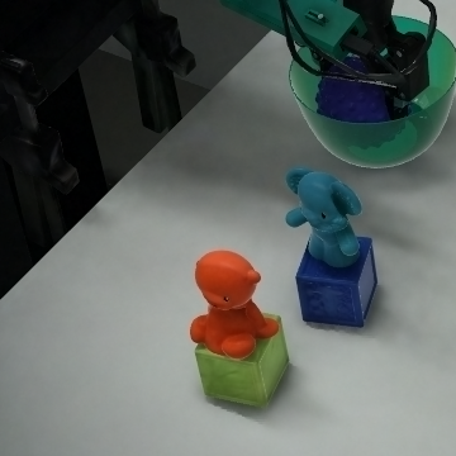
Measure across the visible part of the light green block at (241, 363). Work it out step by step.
Real span ≈ 7.6 cm
Edge pixels: (200, 373), (288, 353)
Span in the image = √((288 − 200)² + (373 − 353)²) = 90 px
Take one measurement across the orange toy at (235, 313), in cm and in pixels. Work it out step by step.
Real span ≈ 8.3 cm
Edge pixels: (232, 358), (241, 256)
Span in the image = √((241 − 232)² + (358 − 256)²) = 102 px
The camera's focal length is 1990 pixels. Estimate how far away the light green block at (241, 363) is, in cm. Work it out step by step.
Depth = focal length × real span / span in the image = 1990 × 7.6 / 90 = 168.0 cm
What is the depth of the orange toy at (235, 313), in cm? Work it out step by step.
Depth = focal length × real span / span in the image = 1990 × 8.3 / 102 = 161.9 cm
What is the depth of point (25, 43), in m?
1.792
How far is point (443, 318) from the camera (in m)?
1.659
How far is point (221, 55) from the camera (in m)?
2.792
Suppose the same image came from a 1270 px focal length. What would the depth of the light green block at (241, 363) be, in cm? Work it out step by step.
Depth = focal length × real span / span in the image = 1270 × 7.6 / 90 = 107.2 cm
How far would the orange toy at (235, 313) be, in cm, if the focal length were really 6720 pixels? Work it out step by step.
Depth = focal length × real span / span in the image = 6720 × 8.3 / 102 = 546.8 cm
